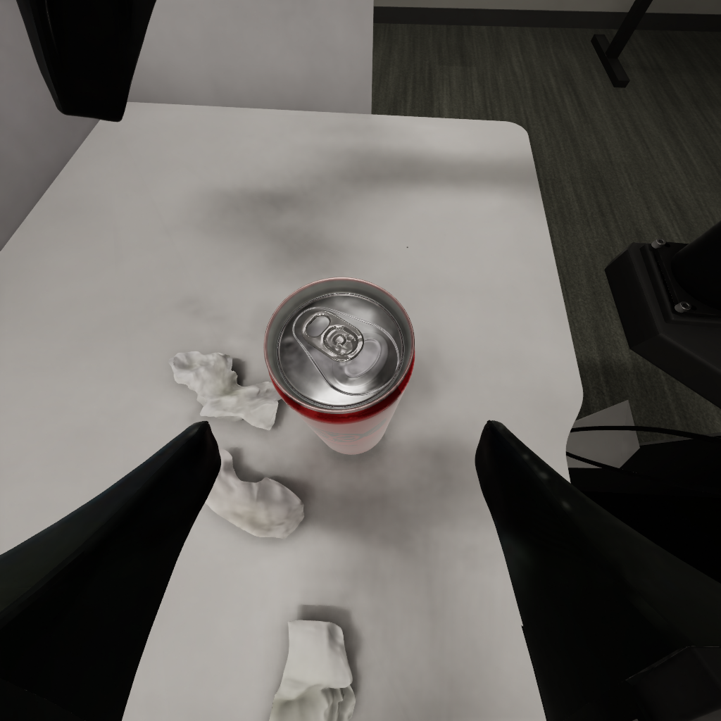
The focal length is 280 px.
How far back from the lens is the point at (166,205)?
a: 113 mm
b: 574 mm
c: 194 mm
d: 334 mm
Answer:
d
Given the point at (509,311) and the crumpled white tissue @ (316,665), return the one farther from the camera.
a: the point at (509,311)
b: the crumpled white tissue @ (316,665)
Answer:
a
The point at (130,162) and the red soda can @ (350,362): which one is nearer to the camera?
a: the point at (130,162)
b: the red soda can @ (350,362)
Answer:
b
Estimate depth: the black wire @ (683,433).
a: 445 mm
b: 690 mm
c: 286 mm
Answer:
c
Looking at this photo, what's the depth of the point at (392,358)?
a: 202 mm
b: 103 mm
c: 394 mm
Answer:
b
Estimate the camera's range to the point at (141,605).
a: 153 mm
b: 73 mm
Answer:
b
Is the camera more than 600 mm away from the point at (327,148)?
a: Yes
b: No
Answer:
b
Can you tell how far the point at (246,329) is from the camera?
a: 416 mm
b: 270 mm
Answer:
b
